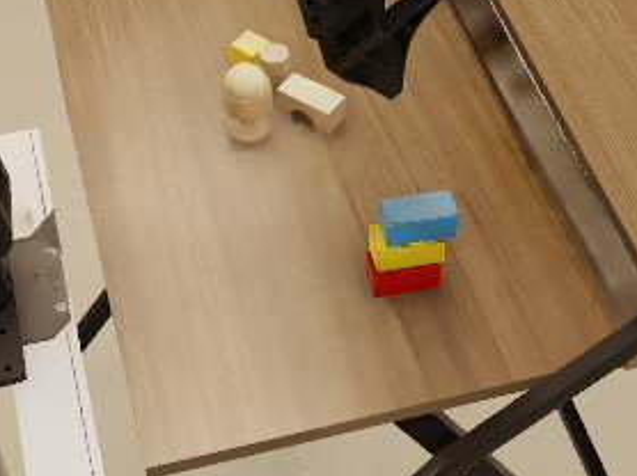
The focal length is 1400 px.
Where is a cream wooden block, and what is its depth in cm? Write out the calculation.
Pixel: (305, 101)
Endpoints: (278, 87), (343, 119)
Apparent span = √((343 - 278)² + (119 - 87)²) = 72 px
Real span ≈ 7.0 cm
Depth = focal length · real span / apparent span = 1400 · 7.0 / 72 = 136.1 cm
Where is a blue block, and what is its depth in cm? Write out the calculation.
Pixel: (409, 209)
Endpoints: (378, 223), (457, 212)
Apparent span = √((457 - 378)² + (223 - 212)²) = 80 px
Real span ≈ 6.7 cm
Depth = focal length · real span / apparent span = 1400 · 6.7 / 80 = 117.2 cm
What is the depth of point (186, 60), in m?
1.419
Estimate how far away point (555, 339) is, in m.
1.191
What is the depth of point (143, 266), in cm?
124.3
